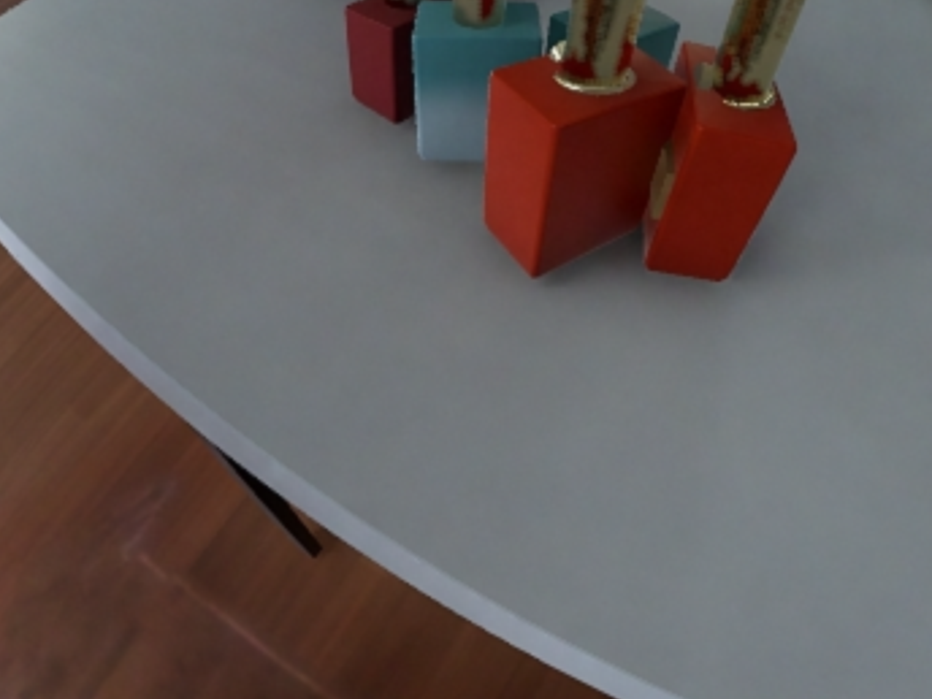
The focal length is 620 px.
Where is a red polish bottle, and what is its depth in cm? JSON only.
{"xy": [567, 204], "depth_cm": 12.6}
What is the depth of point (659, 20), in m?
0.148
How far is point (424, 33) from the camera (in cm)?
13.2
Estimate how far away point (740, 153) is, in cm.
11.4
